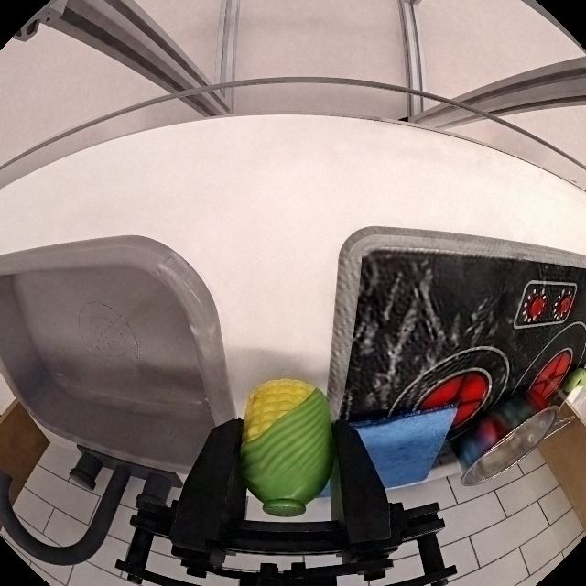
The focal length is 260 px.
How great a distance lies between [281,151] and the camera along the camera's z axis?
0.083m

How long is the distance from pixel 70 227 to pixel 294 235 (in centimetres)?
10.7

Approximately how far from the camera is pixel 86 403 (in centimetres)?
19.1

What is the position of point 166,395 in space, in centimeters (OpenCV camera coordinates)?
(-11.2, 9.0, 20.1)

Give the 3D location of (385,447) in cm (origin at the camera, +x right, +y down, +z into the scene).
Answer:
(5.8, 9.6, 13.6)

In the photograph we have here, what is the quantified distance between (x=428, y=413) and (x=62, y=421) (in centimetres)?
31.4

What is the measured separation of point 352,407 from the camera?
0.127m

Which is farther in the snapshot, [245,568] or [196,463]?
[245,568]

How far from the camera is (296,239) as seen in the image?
96 millimetres

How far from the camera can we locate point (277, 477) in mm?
65

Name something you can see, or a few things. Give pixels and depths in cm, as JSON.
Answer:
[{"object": "spatula", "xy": [573, 379], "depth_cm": 12.5}, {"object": "silver metal pot", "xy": [530, 425], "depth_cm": 14.4}]

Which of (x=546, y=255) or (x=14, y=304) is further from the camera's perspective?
(x=14, y=304)

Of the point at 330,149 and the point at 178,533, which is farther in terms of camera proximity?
the point at 330,149

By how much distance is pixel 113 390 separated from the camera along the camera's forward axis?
0.202m

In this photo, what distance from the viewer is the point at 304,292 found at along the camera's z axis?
10.5 cm

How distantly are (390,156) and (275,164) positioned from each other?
43 millimetres

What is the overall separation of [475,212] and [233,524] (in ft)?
0.480

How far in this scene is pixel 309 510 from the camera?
0.173m
